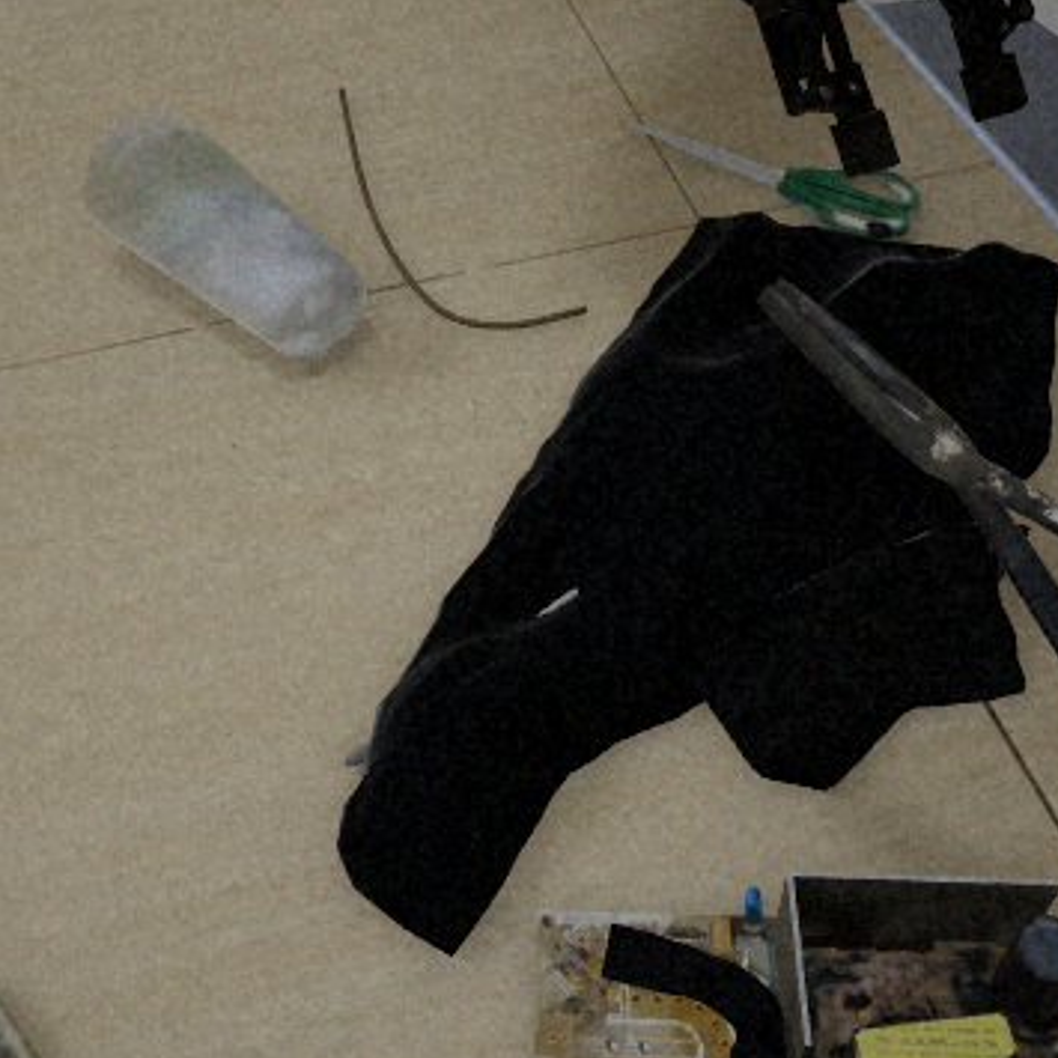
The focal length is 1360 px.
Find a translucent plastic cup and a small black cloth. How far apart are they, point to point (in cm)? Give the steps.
Translucent plastic cup: pixel (284, 266), depth ≈ 62.6 cm
Small black cloth: pixel (827, 651), depth ≈ 51.6 cm
Offset in the image plane ≈ 27.2 cm
Depth offset = 62.6 − 51.6 = 11.0 cm
Straight-line distance = √(offset in the image plane² + depth offset²) = √(27.2² + 11.0²) = 29.3 cm
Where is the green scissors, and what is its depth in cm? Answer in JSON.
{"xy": [835, 186], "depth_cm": 71.8}
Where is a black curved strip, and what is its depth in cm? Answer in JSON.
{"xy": [716, 976], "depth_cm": 43.9}
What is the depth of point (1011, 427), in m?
0.592
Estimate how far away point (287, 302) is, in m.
0.621
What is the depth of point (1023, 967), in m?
0.410
